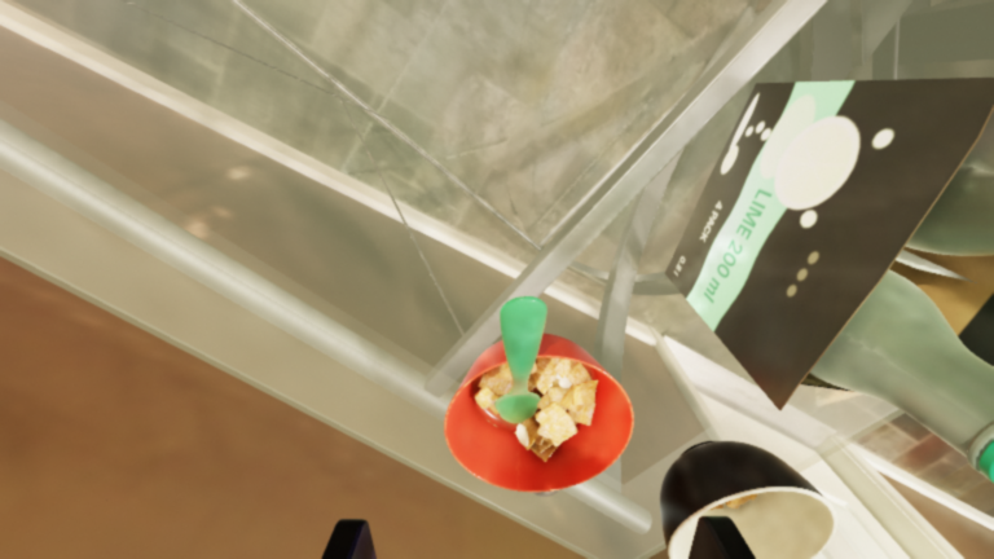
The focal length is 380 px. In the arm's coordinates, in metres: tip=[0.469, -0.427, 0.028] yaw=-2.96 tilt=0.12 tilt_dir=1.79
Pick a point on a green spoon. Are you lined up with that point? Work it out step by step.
Green spoon: pixel (530, 311)
Spot straight below the gripper: (516, 334)
Offset right in the picture ≈ 0.005 m
Offset up in the picture ≈ 0.017 m
Picture right, in the arm's axes = (cos(yaw), sin(yaw)) = (cos(-2.96), sin(-2.96)) = (-0.984, -0.181)
Picture up, in the arm's axes = (-sin(yaw), cos(yaw)) = (0.181, -0.984)
Move = offset right × picture right + offset up × picture up = 0.005 × (-0.984, -0.181) + 0.017 × (0.181, -0.984) = (-0.002, -0.018) m
New position = tip + move = (0.469, -0.427) + (-0.002, -0.018) = (0.467, -0.445) m
Distance to move = √((-0.002)² + (-0.018)²) = 0.018 m
Lined up (within 0.02 m)? 0.018 < 0.02, so yes
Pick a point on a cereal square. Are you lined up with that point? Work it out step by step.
Cereal square: pixel (550, 419)
Spot straight below the gripper: (516, 334)
Offset right in the picture ≈ 0.029 m
Offset up in the picture ≈ -0.098 m
Picture right, in the arm's axes = (cos(yaw), sin(yaw)) = (cos(-2.96), sin(-2.96)) = (-0.984, -0.181)
Picture up, in the arm's axes = (-sin(yaw), cos(yaw)) = (0.181, -0.984)
Move = offset right × picture right + offset up × picture up = 0.029 × (-0.984, -0.181) + (-0.098) × (0.181, -0.984) = (-0.046, 0.091) m
New position = tip + move = (0.469, -0.427) + (-0.046, 0.091) = (0.423, -0.336) m
Distance to move = √((-0.046)² + 0.091²) = 0.102 m
Lined up (within 0.02 m)? 0.102 ≥ 0.02, so no
